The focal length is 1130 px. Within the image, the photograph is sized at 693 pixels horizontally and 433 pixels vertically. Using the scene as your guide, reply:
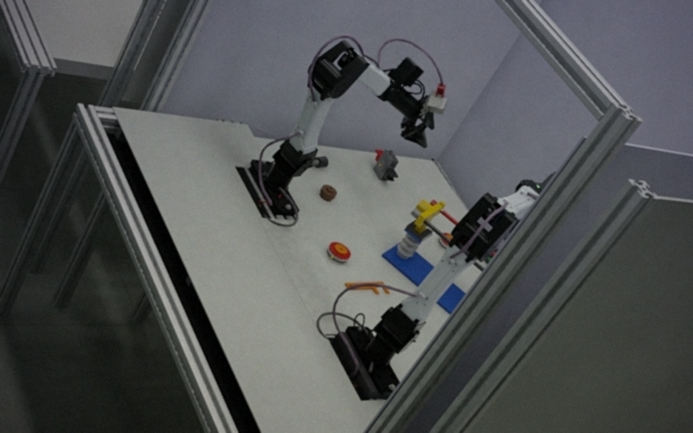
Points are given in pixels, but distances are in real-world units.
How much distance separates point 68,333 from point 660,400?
1.78m

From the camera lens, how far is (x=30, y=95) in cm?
299.0

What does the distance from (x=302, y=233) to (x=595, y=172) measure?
1198 mm

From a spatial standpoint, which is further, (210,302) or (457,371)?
(210,302)

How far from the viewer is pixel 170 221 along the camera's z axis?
2673 millimetres

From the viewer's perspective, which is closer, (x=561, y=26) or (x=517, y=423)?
(x=517, y=423)

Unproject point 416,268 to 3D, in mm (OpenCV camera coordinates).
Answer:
(188, 139, 3028)

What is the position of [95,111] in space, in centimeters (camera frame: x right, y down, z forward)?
(-64.0, -26.8, 287.7)

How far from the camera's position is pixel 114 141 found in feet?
9.52

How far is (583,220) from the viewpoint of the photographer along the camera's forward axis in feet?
6.49

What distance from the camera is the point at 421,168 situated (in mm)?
3491

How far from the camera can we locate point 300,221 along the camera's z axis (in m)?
2.93

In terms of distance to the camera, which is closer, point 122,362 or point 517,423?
point 517,423

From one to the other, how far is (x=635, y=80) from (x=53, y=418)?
5.975 ft

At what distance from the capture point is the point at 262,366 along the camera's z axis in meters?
2.44

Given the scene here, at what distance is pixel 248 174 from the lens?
2994 millimetres

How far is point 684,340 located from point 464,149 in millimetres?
1465
